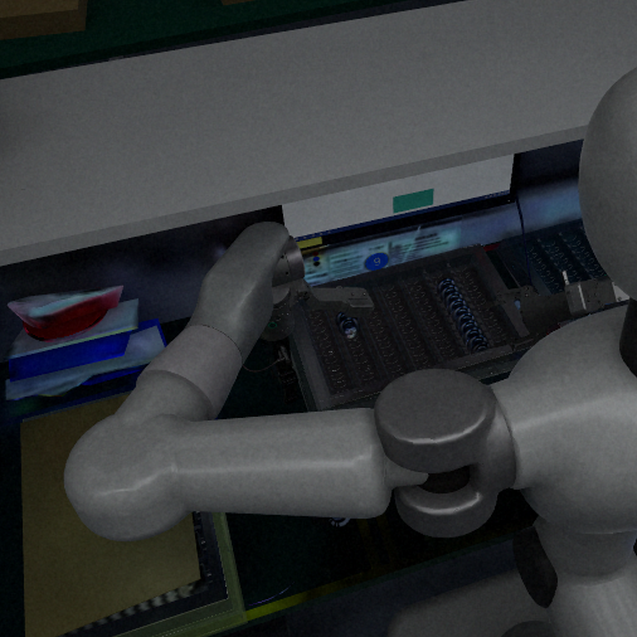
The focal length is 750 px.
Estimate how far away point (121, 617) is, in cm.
101.4
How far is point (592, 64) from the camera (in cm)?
108.4
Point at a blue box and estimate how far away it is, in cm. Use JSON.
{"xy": [63, 356], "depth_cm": 126.7}
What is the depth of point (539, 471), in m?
0.674
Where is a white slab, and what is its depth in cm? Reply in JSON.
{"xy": [63, 382], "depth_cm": 127.2}
